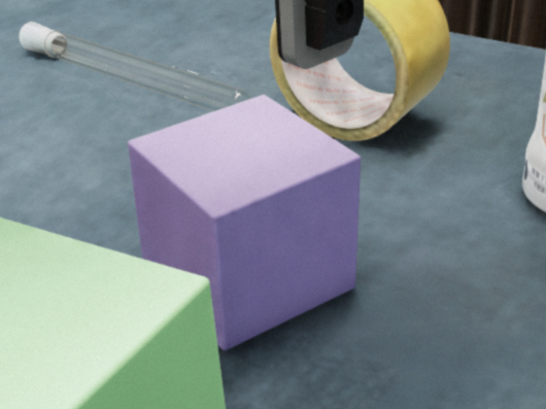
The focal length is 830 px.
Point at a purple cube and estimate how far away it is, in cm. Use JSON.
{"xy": [285, 210], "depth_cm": 32.0}
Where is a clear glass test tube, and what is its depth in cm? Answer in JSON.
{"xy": [183, 83], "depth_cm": 51.7}
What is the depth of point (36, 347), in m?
0.141
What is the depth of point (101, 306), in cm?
15.0
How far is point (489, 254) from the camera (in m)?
0.389
